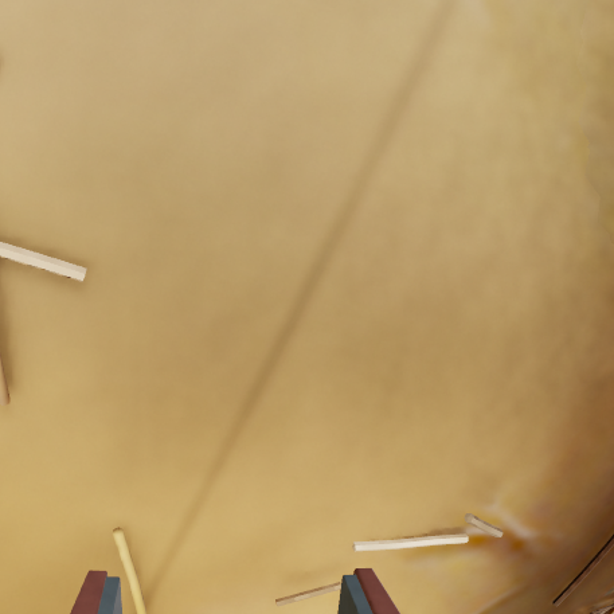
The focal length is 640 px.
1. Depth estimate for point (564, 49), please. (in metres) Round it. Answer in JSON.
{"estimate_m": 0.13}
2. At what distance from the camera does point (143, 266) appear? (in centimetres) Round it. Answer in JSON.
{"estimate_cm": 14}
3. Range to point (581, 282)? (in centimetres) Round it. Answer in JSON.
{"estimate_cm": 17}
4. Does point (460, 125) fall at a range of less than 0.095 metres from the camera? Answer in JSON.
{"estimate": false}
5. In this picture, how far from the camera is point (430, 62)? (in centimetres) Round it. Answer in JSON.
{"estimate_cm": 13}
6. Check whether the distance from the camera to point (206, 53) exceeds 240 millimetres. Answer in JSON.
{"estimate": false}
